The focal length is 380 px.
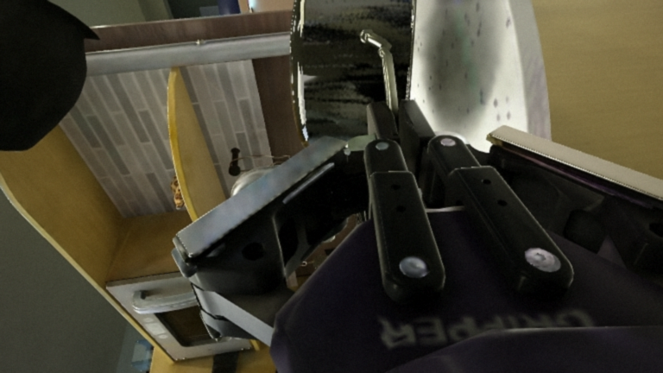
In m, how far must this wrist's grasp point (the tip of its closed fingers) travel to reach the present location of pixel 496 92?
0.064

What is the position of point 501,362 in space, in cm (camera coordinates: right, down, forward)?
(1.8, 1.8, 4.0)

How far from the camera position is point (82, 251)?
51.8 cm

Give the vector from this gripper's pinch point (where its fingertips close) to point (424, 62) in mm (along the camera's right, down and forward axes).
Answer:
(44, -65, 119)

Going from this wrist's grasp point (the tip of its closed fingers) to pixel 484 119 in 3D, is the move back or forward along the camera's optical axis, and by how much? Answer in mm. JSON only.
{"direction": "forward", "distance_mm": 39}

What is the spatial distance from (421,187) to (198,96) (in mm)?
435

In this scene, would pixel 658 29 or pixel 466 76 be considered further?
pixel 658 29

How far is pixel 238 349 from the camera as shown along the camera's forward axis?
0.784 m

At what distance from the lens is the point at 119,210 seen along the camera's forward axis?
0.630m

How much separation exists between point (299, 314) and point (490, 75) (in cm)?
17.0

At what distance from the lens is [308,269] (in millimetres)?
893

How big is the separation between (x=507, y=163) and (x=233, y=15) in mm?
429

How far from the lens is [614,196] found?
0.319ft

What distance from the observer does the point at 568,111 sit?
0.311 m

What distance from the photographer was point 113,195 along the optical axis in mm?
604

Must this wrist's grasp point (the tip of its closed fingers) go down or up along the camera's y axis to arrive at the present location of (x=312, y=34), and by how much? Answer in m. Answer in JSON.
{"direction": "up", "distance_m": 0.043}

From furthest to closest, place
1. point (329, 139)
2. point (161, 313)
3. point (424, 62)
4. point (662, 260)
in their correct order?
point (161, 313) > point (424, 62) > point (329, 139) > point (662, 260)

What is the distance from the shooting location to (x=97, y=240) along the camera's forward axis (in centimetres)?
55.7

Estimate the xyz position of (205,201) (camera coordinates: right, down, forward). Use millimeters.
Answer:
(-170, 20, 510)

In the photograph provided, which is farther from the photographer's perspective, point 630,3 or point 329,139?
point 630,3

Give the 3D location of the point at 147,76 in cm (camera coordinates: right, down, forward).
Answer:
(-22.9, -13.6, 47.0)

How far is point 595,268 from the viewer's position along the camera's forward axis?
8.1 centimetres

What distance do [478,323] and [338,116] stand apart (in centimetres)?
13.6

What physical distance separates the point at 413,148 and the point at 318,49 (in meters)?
0.073

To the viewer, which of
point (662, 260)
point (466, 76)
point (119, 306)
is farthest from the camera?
point (119, 306)

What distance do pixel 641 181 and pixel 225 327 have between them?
11.1cm

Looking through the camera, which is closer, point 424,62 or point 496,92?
point 496,92
